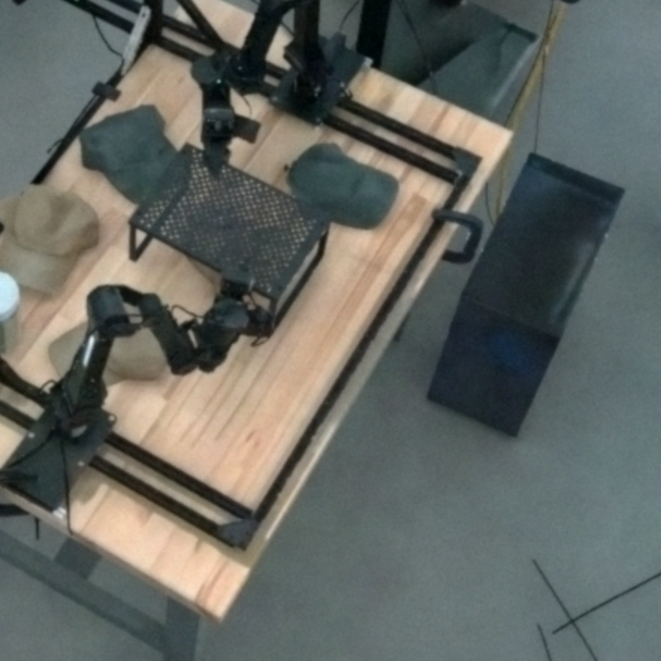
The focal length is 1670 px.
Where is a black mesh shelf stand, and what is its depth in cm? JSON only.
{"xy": [302, 248], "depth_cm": 309.7}
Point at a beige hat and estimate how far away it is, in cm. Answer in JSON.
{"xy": [59, 225], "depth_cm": 326.8}
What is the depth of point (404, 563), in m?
3.786
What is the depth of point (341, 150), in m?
3.441
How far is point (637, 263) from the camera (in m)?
4.258
